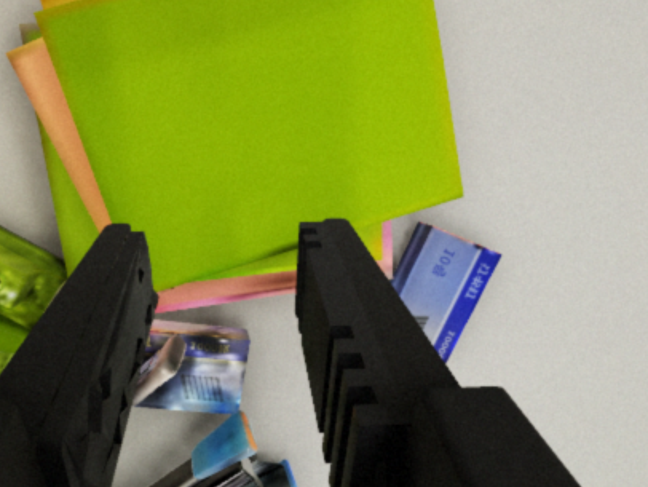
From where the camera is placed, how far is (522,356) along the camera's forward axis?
194 millimetres

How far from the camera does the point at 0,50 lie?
0.118 m

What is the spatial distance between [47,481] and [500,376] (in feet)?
0.618

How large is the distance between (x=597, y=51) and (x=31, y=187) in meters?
0.195

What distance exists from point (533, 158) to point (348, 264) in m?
0.142

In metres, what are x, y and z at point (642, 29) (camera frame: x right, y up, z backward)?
(0.104, 0.072, -0.178)

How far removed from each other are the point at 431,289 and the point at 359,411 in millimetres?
132

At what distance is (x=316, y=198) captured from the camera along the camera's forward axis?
13.1 centimetres

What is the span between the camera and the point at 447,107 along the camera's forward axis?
137mm

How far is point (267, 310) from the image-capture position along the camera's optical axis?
15.9cm

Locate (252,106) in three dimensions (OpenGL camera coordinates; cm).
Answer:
(-2.1, 3.7, -12.0)

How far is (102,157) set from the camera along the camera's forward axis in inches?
4.36

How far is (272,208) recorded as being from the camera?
0.128 metres

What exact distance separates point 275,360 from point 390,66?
104mm

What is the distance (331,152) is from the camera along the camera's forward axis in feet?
0.425

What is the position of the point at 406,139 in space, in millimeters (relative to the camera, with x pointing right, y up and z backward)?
(21, 29, -135)

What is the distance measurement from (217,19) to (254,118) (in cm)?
2.6

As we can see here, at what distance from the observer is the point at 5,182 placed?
0.124m
